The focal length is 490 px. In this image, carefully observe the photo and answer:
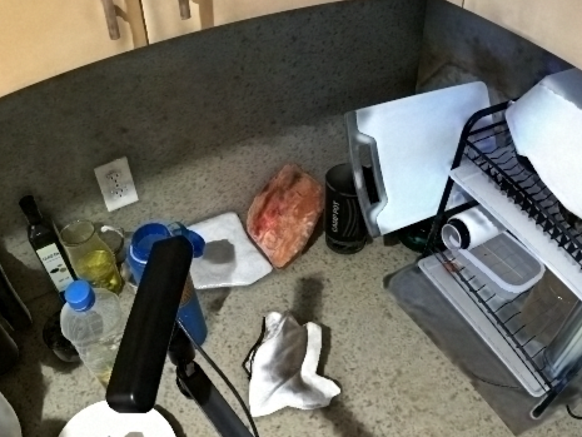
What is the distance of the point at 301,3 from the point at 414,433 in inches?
27.42

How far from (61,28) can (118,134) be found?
1.435 feet

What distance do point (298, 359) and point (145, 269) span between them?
466 millimetres

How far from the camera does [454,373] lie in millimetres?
846

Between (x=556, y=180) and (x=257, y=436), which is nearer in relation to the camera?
(x=257, y=436)

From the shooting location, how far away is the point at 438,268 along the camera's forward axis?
100.0cm

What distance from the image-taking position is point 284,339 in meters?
0.851

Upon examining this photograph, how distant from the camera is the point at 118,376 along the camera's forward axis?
362 millimetres

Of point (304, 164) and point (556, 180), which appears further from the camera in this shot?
point (304, 164)

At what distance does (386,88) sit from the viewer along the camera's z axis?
116.6 centimetres

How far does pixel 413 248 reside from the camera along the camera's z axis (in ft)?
3.506

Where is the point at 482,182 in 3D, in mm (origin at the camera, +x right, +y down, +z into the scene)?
(345, -69, 837)

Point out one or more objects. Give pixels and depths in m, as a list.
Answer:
- chopping board (417, 173): 0.915 m
- orange slab (288, 222): 1.057 m
- dish rack (531, 212): 0.719 m
- dark glass bottle (0, 284): 0.838 m

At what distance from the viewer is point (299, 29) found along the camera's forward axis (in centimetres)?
94.6

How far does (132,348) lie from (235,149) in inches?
28.59

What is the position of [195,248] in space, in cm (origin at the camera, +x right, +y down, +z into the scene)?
(-18.1, 5.6, 91.7)

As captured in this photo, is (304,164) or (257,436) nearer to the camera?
(257,436)

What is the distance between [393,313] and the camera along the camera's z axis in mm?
953
